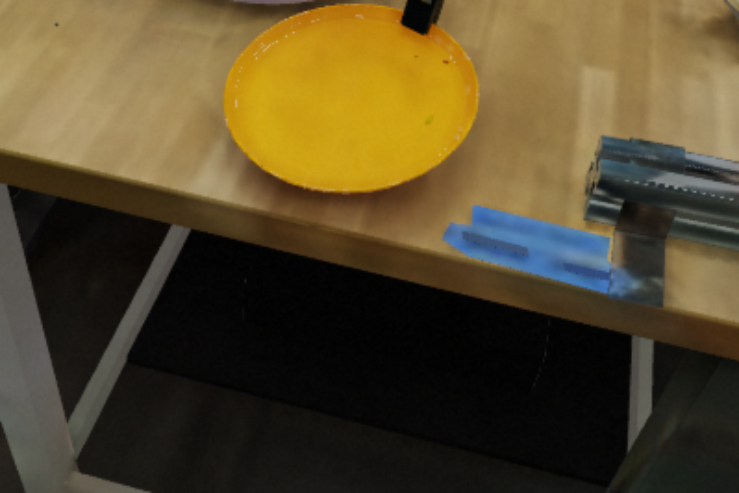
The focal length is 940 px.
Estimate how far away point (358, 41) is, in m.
0.693
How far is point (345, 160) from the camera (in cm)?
62.9
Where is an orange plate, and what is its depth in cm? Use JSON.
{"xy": [304, 97], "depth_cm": 66.3}
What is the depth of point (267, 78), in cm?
67.6
